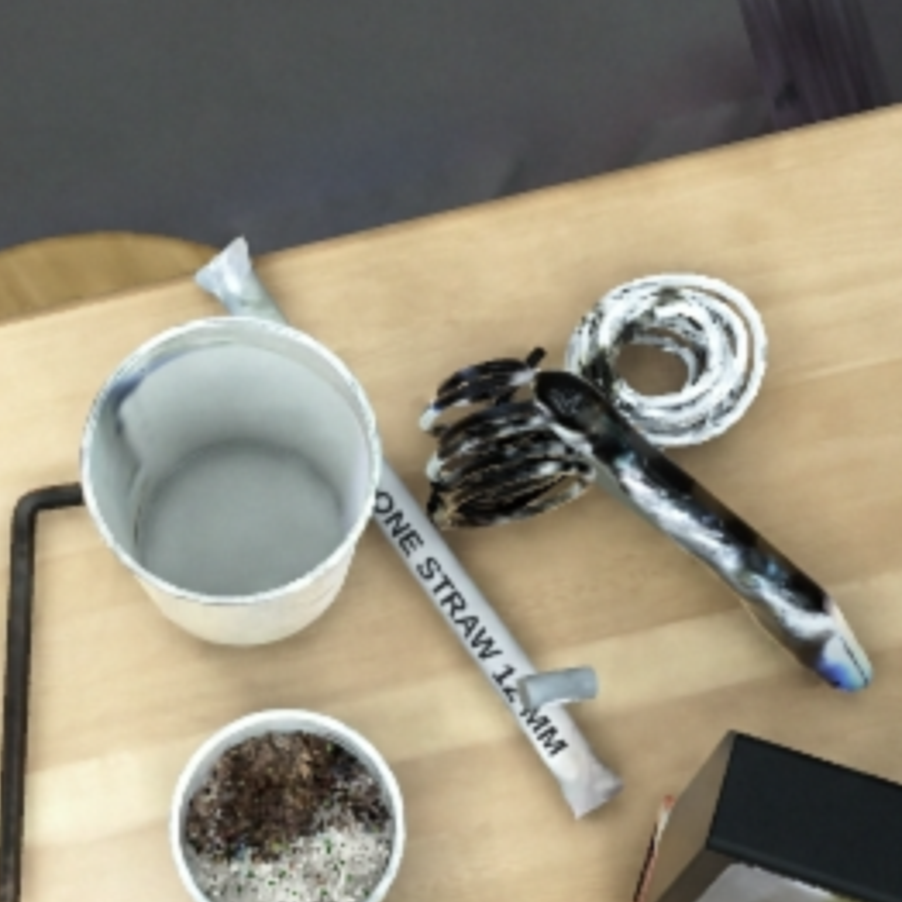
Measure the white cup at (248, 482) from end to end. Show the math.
True size ≈ 10.8 cm
Edges: (124, 358), (344, 578)
Apparent size = sqrt((344 - 124)^2 + (578 - 358)^2) = 311 px
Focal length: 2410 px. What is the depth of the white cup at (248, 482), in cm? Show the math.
Depth = focal length * true size / apparent size = 2410 * 10.8 / 311 = 83.7 cm
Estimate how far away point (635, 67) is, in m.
1.989
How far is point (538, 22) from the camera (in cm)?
200.4
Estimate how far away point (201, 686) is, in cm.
88.5
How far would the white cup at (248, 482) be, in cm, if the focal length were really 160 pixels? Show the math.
Depth = focal length * true size / apparent size = 160 * 10.8 / 311 = 5.6 cm
